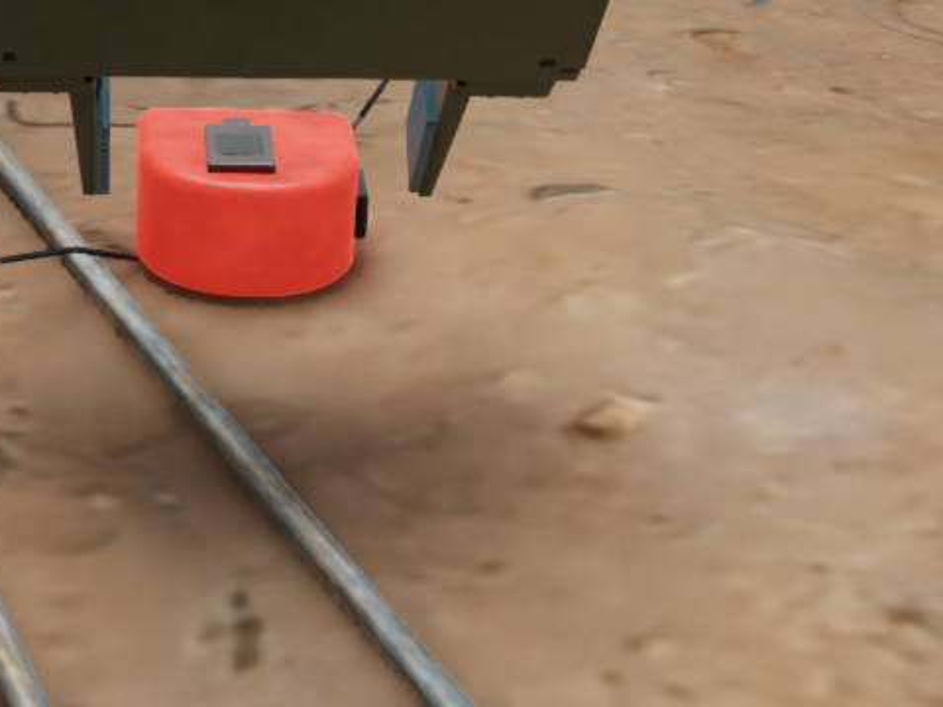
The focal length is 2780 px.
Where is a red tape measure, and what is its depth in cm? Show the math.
Location: (285, 197)
Edges: (135, 202), (369, 202)
Apparent span = 369 - 135 = 234 px
Actual span ≈ 6.9 cm
Depth = focal length · actual span / apparent span = 2780 · 6.9 / 234 = 82.0 cm
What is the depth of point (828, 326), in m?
0.802
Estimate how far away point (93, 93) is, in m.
0.723
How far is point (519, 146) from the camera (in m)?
0.935
